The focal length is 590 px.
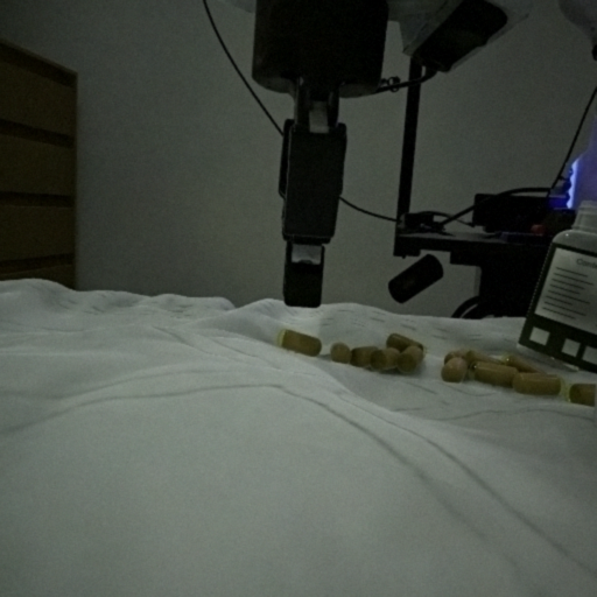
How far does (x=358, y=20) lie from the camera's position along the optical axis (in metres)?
0.306

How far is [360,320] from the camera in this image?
0.435m

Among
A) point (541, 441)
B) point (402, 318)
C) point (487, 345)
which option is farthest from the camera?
point (402, 318)

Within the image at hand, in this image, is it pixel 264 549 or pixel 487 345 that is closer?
pixel 264 549

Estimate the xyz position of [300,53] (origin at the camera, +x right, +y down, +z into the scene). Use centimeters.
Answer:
(0.1, -12.6, 30.5)

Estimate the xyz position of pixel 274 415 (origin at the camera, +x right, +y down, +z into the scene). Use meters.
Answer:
(-0.007, 0.033, 0.165)

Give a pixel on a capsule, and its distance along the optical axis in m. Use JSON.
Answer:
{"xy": [287, 336], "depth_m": 0.360}

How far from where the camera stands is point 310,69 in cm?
30.6

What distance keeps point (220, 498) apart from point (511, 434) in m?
0.130

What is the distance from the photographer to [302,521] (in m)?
0.125

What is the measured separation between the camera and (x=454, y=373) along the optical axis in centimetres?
32.4

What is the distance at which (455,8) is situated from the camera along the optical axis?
0.307 metres

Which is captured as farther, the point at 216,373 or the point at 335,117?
the point at 335,117

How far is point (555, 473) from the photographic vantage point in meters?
0.173

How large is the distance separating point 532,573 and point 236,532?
0.064 m

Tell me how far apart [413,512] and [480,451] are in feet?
0.144

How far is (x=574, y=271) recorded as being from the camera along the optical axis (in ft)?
1.269

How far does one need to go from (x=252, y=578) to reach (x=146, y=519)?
0.025m
